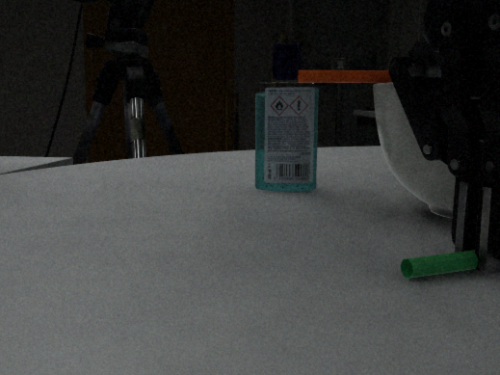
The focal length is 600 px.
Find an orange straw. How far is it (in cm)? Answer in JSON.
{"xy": [325, 76], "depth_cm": 39.4}
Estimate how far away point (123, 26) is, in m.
1.01
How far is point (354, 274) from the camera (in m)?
0.26
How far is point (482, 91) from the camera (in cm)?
24.3
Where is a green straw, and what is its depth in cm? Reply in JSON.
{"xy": [441, 260], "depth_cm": 25.2}
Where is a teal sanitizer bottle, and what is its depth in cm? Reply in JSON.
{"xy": [276, 151], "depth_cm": 47.7}
